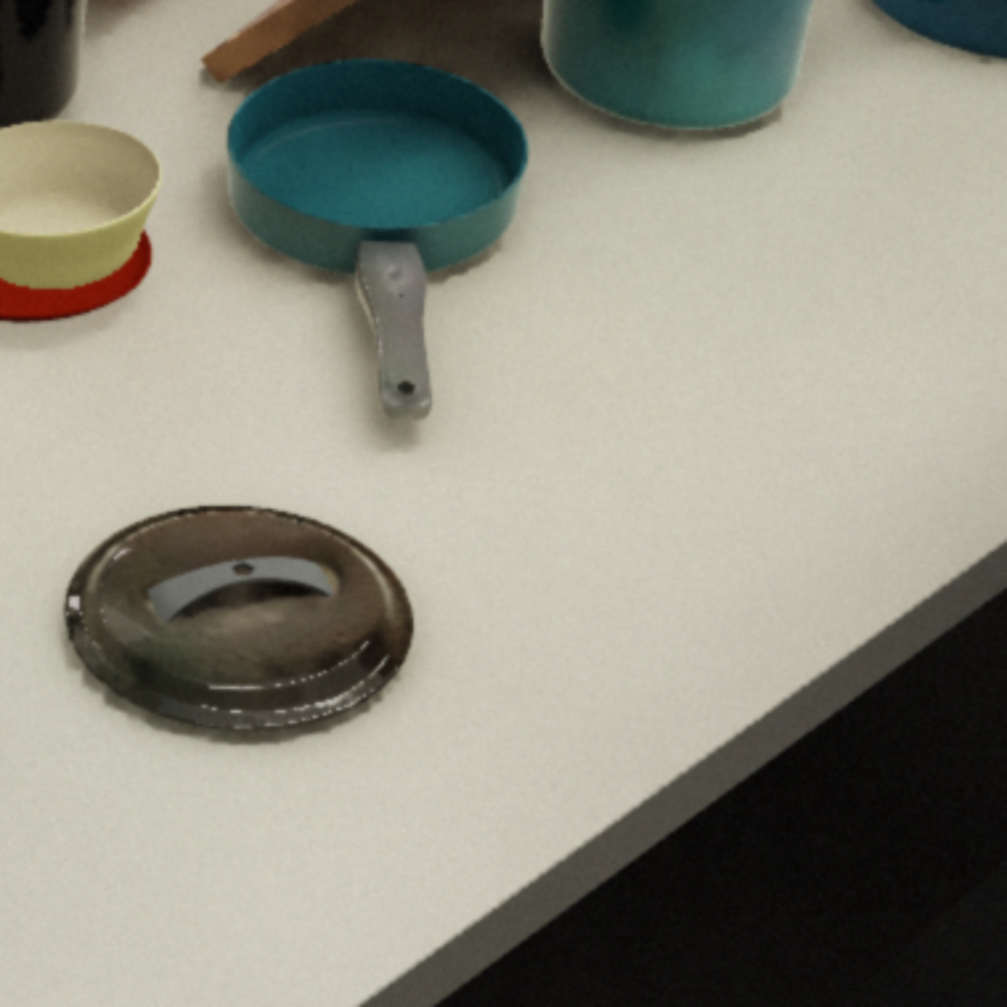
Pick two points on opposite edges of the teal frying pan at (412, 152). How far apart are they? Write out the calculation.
Actual size ≈ 9.4 cm
Edge pixels: (228, 162), (458, 262)
Apparent size = √((458 - 228)² + (262 - 162)²) = 251 px
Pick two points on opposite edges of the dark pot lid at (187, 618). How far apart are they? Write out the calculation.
Actual size ≈ 11.4 cm
Edge pixels: (63, 618), (412, 618)
Apparent size = 412 - 63 = 349 px
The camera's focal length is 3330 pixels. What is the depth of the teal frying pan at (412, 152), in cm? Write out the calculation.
Distance = focal length × actual size / apparent size = 3330 × 9.4 / 251 = 124.7 cm
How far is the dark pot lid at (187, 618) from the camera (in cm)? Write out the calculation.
Distance = focal length × actual size / apparent size = 3330 × 11.4 / 349 = 108.8 cm
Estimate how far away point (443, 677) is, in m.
1.077
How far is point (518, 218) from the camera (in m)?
1.281
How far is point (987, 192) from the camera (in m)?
1.311
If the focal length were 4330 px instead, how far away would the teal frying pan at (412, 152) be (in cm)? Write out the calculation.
Distance = focal length × actual size / apparent size = 4330 × 9.4 / 251 = 162.2 cm
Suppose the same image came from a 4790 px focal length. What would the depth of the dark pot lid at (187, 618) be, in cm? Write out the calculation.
Distance = focal length × actual size / apparent size = 4790 × 11.4 / 349 = 156.5 cm
